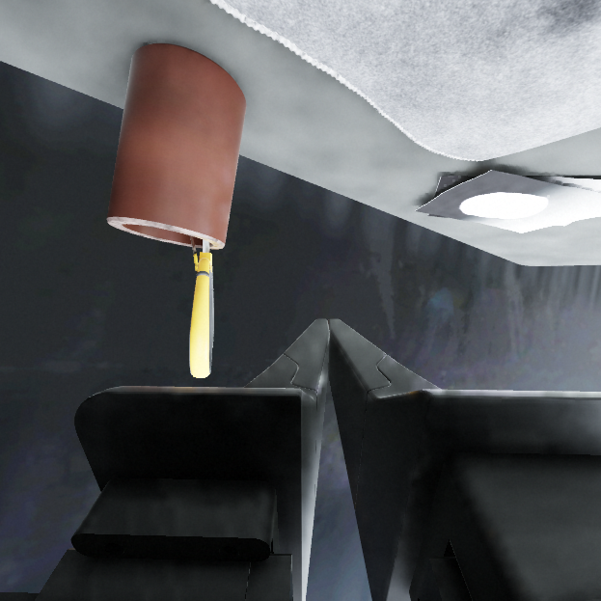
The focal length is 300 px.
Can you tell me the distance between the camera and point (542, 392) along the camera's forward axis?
0.118 feet

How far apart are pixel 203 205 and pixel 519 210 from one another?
332 millimetres

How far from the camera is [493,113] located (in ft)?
0.655

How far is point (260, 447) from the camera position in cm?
3.8

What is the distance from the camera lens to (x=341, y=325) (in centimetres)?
9.9

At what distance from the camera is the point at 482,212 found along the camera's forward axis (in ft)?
1.161

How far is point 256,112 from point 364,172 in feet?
0.424

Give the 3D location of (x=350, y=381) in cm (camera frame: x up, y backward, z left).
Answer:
(-1.9, -7.1, -1.2)

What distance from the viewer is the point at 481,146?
23.7 centimetres

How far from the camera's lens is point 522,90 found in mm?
177

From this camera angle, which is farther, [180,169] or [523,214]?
[523,214]

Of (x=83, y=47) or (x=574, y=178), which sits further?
(x=574, y=178)

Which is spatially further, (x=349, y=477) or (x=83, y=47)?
(x=83, y=47)

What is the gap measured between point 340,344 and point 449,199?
319mm

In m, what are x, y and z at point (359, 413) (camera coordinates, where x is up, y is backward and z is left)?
(-0.025, -0.065, -0.013)

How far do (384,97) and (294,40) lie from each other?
0.068 metres

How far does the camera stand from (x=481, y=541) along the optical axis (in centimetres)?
3.0
